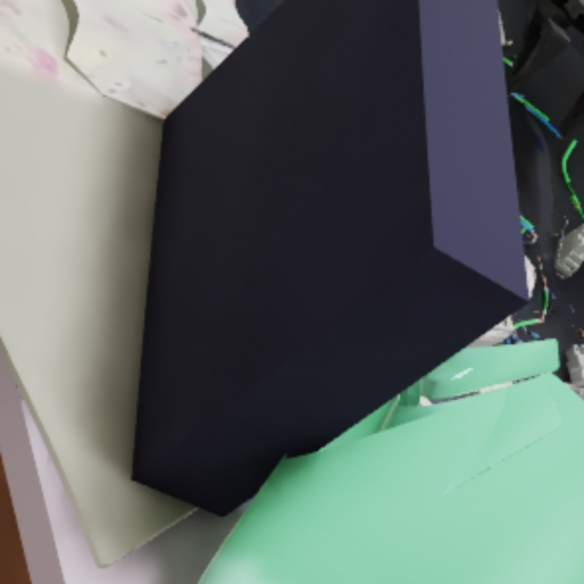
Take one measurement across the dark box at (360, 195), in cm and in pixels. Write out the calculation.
True span ≈ 29.9 cm
Edges: (136, 416), (502, 57)
Apparent span = √((502 − 136)² + (416 − 57)²) = 513 px
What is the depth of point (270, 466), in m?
0.899
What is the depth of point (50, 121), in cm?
101.5
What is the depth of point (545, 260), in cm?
135.8
